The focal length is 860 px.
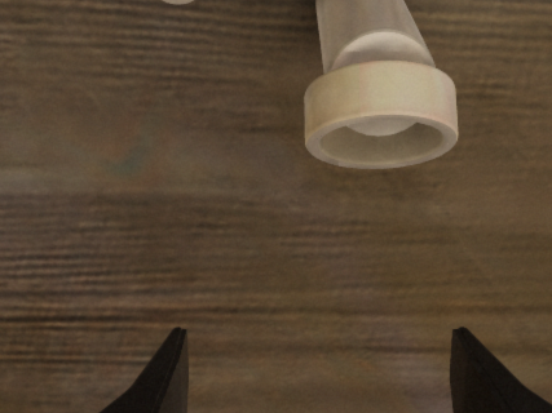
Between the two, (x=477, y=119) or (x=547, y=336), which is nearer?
(x=477, y=119)

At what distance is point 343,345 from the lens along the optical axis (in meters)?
0.372

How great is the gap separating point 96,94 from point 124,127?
0.052 ft

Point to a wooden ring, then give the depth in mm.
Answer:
(415, 87), 210 mm

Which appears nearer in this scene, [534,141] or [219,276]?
[534,141]

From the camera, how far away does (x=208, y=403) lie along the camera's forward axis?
38.5 cm

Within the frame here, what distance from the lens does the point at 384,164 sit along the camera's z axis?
242 mm

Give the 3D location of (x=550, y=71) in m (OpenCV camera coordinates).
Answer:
(0.100, -0.049, 0.318)

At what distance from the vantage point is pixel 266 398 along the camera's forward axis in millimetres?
384

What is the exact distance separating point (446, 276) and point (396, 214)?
1.46 inches

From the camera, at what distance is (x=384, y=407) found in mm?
387

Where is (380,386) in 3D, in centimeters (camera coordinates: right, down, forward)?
(4.7, 8.1, 38.2)

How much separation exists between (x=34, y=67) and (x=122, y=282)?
0.312 feet

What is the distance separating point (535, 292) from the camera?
14.18 inches

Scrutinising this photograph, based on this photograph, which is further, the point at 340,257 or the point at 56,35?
the point at 340,257

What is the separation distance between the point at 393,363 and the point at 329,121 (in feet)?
0.624

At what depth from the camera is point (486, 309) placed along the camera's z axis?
36.4 cm

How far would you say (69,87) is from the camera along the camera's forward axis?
12.55 inches
